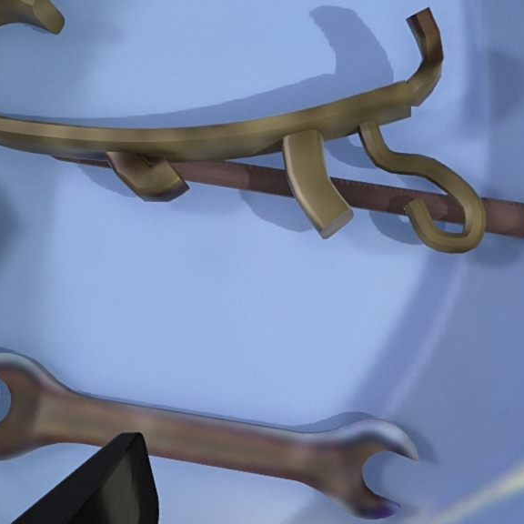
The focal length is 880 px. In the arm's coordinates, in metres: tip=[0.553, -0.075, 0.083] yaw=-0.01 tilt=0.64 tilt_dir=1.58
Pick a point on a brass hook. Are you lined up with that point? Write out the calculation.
Brass hook: pixel (327, 215)
Going straight down, the gripper lands at: (399, 395)
Offset right in the picture ≈ -0.017 m
Offset up in the picture ≈ 0.049 m
Picture right, in the arm's axes = (cos(yaw), sin(yaw)) = (cos(-0.01), sin(-0.01)) = (1.000, -0.010)
Picture up, in the arm's axes = (-sin(yaw), cos(yaw)) = (0.010, 1.000)
Move = offset right · picture right + offset up · picture up = -0.017 · (1.000, -0.010) + 0.049 · (0.010, 1.000) = (-0.017, 0.049) m
New position = tip + move = (0.553, -0.075) + (-0.017, 0.049) = (0.536, -0.026) m
Distance to move = √((-0.017)² + 0.049²) = 0.052 m
Lined up (within 0.02 m)? 0.052 ≥ 0.02, so no
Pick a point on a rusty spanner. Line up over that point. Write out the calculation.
Rusty spanner: pixel (33, 418)
Going straight down, the gripper lands at: (399, 395)
Offset right in the picture ≈ -0.102 m
Offset up in the picture ≈ -0.003 m
Picture right, in the arm's axes = (cos(yaw), sin(yaw)) = (cos(-0.01), sin(-0.01)) = (1.000, -0.010)
Picture up, in the arm's axes = (-sin(yaw), cos(yaw)) = (0.010, 1.000)
Move = offset right · picture right + offset up · picture up = -0.102 · (1.000, -0.010) + (-0.003) · (0.010, 1.000) = (-0.102, -0.002) m
New position = tip + move = (0.553, -0.075) + (-0.102, -0.002) = (0.451, -0.077) m
Distance to move = √((-0.102)² + (-0.002)²) = 0.102 m
Lined up already (within 0.02 m)? 0.102 ≥ 0.02, so no
